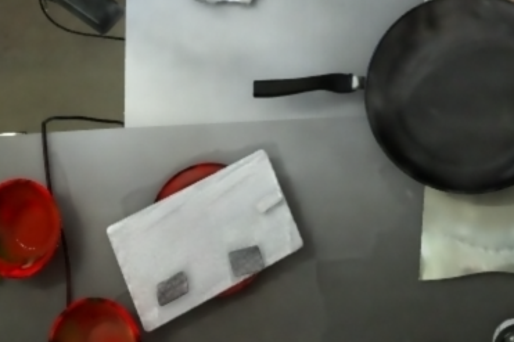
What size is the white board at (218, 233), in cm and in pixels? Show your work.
Real size ~ 30.6 cm
Edges: (125, 281), (285, 199)
Size in the image = sqrt((285 - 125)**2 + (281 - 199)**2) = 180 px
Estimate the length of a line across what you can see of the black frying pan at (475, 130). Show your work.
Real size ~ 28.3 cm
Edges: (388, 29), (464, 193)
Size in the image = sqrt((464 - 388)**2 + (193 - 29)**2) = 181 px
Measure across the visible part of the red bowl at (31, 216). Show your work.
Real size ~ 16.9 cm
Edges: (17, 178), (17, 277)
Size in the image = 277 - 178 = 99 px
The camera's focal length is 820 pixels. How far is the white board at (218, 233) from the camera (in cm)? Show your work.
Distance = focal length * real size / size in the image = 820 * 30.6 / 180 = 139.4 cm
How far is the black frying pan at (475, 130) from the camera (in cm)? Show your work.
Distance = focal length * real size / size in the image = 820 * 28.3 / 181 = 128.2 cm
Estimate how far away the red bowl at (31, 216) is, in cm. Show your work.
Distance = focal length * real size / size in the image = 820 * 16.9 / 99 = 140.0 cm
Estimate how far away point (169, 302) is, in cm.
135.3
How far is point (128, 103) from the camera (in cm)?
147.1
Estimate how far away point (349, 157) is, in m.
1.353
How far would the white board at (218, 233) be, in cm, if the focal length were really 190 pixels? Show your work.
Distance = focal length * real size / size in the image = 190 * 30.6 / 180 = 32.3 cm
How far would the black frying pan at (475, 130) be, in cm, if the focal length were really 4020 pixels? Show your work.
Distance = focal length * real size / size in the image = 4020 * 28.3 / 181 = 628.5 cm
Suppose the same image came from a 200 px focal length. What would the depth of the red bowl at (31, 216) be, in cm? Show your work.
Distance = focal length * real size / size in the image = 200 * 16.9 / 99 = 34.1 cm
